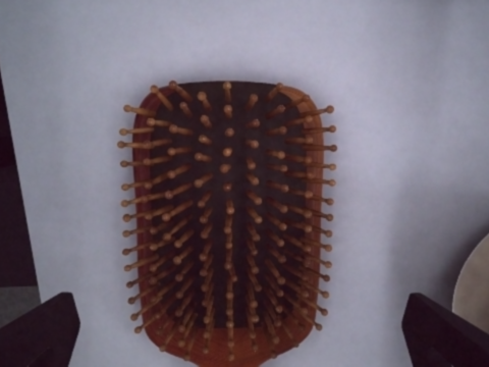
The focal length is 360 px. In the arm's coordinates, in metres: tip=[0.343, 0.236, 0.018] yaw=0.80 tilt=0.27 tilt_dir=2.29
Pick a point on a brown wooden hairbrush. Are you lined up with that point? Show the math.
Brown wooden hairbrush: pixel (217, 299)
Where the gripper would land: (240, 253)
Gap right in the image ≈ -0.010 m
Gap up in the image ≈ -0.022 m
Image right, in the arm's axes = (cos(yaw), sin(yaw)) = (cos(0.80), sin(0.80)) = (0.697, 0.717)
Image up, in the arm's axes = (-sin(yaw), cos(yaw)) = (-0.717, 0.697)
Move = gap right × image right + gap up × image up = -0.010 × (0.697, 0.717) + (-0.022) × (-0.717, 0.697) = (0.009, -0.023) m
Target = tip + move = (0.343, 0.236) + (0.009, -0.023) = (0.352, 0.213) m
Distance to move = √(0.009² + (-0.023)²) = 0.025 m
Lined up (within 0.02 m)? 0.025 ≥ 0.02, so no
